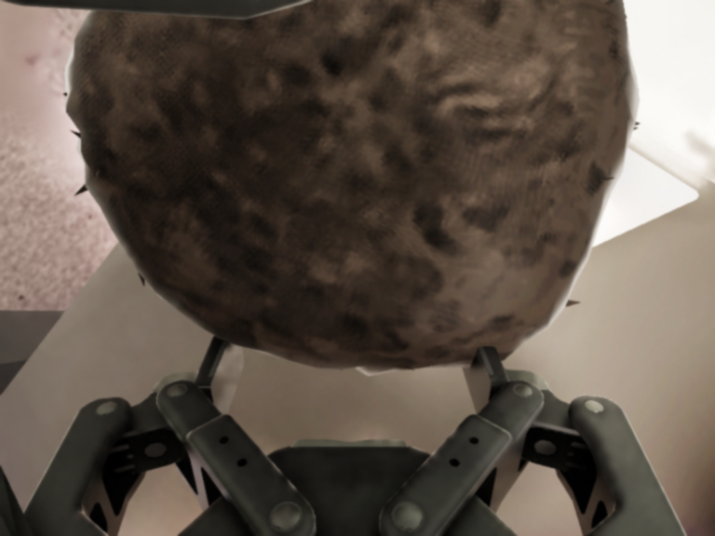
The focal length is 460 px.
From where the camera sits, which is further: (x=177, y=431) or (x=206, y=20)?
(x=206, y=20)

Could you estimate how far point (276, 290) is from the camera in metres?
0.154

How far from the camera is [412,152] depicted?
0.155 meters

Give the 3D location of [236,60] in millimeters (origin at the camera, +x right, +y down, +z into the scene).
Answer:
(-40, -70, 156)

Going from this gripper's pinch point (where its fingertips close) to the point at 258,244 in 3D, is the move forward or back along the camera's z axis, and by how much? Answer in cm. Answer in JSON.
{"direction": "back", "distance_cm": 4.1}

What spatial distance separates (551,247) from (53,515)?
15.5 centimetres

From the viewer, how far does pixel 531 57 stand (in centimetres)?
15.8

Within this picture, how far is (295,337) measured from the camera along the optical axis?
15.6cm

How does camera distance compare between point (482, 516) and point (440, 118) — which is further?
point (440, 118)

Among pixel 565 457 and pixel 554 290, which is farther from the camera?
pixel 554 290

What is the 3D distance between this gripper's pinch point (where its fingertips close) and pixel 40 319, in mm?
796

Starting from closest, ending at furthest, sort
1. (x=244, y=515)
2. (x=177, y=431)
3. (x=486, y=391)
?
(x=244, y=515) < (x=177, y=431) < (x=486, y=391)

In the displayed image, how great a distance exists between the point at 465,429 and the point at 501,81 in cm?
11.3

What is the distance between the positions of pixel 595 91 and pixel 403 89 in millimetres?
66

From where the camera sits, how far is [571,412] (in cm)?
13.2

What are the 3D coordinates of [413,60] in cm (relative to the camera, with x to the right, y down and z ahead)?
(1.9, -7.0, 15.6)

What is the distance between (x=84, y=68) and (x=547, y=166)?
6.40 inches

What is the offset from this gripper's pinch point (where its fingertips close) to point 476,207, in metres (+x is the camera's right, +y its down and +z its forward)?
(0.042, -0.042, -0.040)

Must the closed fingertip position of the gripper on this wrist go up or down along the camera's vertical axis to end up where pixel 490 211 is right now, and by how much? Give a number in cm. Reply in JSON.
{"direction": "up", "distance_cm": 4.1}

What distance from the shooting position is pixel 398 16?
15.7cm

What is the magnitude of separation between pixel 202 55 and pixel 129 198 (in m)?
0.054

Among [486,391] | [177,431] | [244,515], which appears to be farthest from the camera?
[486,391]

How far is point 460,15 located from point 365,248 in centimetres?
8.6

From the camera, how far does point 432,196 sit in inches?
6.06

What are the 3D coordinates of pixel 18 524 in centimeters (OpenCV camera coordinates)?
(-6.8, 5.1, 9.3)

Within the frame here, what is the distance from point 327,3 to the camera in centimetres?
15.7

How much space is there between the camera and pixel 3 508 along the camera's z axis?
0.301ft
